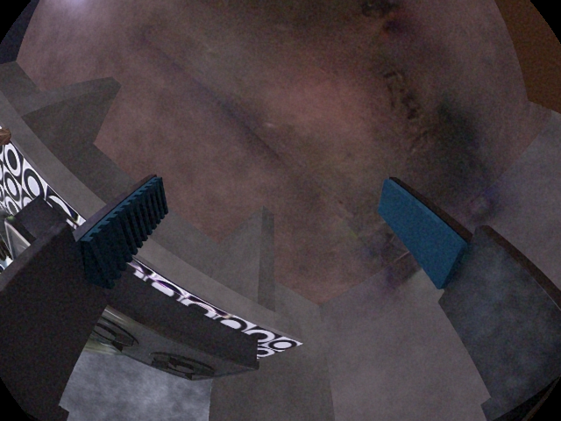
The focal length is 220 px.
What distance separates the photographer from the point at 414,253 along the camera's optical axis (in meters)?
0.064

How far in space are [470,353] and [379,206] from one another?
68 mm

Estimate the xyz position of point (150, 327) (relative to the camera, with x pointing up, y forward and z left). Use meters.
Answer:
(-0.241, 0.366, 0.268)

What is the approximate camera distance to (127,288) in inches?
15.15

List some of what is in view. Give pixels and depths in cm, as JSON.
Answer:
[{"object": "flat metal box", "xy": [168, 349], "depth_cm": 43.5}]

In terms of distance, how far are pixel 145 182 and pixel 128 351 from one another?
2.437 ft

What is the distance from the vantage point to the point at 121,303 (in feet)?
1.161

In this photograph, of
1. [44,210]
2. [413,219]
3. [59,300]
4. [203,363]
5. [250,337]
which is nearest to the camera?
[59,300]

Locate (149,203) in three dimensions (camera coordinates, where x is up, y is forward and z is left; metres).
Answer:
(0.002, 0.071, 0.047)

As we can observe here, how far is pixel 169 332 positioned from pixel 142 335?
0.085 metres

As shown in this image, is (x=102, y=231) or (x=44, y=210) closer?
(x=102, y=231)

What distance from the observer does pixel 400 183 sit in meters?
0.079

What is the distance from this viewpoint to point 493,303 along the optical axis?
3.1cm

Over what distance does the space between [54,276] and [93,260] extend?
0.51 inches

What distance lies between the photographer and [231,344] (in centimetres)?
50.3

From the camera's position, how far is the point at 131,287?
0.394 metres

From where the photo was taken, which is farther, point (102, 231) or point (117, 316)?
point (117, 316)

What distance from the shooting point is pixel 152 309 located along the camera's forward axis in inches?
15.96
